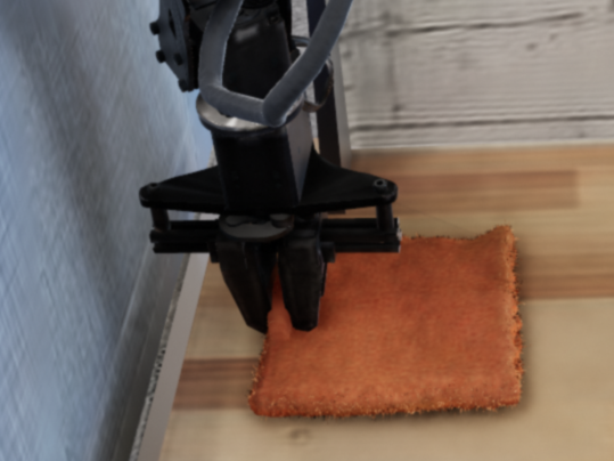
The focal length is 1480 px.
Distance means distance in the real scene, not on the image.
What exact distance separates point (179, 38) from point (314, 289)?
0.12m

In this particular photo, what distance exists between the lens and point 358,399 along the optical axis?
566mm

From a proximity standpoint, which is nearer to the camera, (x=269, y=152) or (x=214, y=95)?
(x=214, y=95)

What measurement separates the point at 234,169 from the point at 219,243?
0.116ft

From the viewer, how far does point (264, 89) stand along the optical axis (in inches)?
20.99

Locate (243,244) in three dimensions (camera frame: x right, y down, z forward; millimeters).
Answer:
(-25, 6, 575)

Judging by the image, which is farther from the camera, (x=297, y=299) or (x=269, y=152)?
(x=297, y=299)

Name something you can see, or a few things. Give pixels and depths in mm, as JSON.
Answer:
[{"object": "orange cloth", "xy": [391, 322], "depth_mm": 598}]

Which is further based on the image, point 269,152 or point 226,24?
point 269,152

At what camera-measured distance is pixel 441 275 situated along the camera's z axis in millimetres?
613

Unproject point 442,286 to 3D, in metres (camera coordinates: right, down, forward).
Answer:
(0.055, 0.023, 0.606)

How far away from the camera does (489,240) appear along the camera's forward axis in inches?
24.68

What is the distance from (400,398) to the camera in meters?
0.56

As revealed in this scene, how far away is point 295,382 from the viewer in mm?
576

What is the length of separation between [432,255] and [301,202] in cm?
8.7

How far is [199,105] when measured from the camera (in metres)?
0.55

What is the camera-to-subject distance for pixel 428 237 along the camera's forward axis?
0.64m

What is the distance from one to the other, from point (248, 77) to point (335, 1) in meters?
0.15
